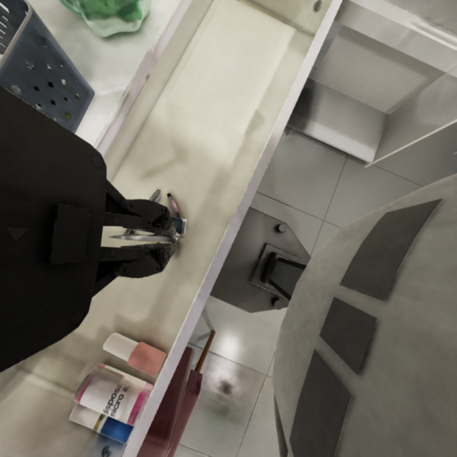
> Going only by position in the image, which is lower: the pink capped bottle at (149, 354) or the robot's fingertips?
the pink capped bottle at (149, 354)
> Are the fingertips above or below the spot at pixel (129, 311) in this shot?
above
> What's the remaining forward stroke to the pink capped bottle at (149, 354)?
0.080 metres
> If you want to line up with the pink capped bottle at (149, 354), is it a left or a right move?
left
